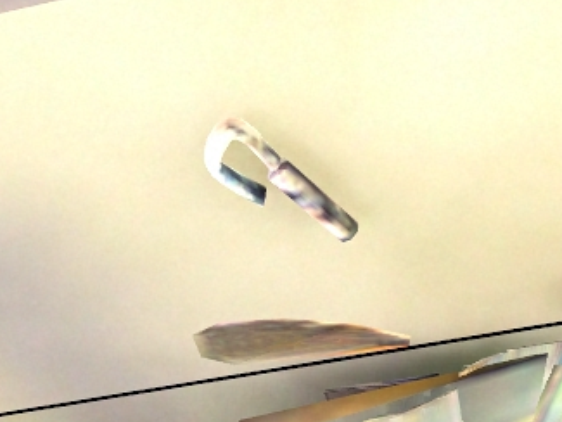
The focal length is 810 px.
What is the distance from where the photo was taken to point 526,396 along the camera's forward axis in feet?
0.49

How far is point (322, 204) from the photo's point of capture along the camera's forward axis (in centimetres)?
11.5

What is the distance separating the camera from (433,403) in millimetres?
138

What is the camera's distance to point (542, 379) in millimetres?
147

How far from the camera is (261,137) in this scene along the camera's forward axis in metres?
0.11

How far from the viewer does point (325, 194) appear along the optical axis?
116 mm

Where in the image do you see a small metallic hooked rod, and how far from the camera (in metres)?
[229,132], 0.106 metres
